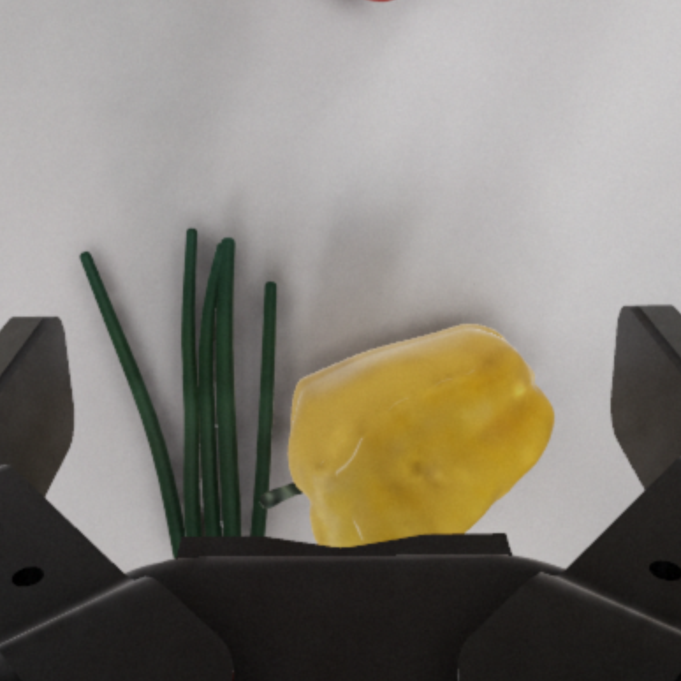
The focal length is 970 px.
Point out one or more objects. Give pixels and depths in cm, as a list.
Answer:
- green onion (227, 461): 36.3 cm
- yellow bell pepper (405, 414): 30.6 cm

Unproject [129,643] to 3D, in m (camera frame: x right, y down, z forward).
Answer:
(-0.014, 0.020, 0.067)

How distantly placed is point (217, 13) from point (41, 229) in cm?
9.9

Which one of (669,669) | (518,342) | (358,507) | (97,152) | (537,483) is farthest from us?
(537,483)

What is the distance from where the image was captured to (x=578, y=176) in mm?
334

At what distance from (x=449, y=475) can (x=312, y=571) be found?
0.762 ft

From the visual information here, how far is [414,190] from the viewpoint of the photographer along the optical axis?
1.102 ft

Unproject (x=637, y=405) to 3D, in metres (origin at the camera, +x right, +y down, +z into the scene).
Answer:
(0.042, 0.009, 0.141)

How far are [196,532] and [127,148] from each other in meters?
0.147

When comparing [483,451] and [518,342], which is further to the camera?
[518,342]

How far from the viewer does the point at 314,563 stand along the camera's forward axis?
0.290ft

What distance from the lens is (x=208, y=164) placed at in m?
0.331

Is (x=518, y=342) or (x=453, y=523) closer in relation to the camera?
(x=453, y=523)

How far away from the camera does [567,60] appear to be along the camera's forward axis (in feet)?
1.045

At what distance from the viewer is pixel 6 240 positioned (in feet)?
1.120

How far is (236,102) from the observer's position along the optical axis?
1.058ft

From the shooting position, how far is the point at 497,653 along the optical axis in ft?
0.215
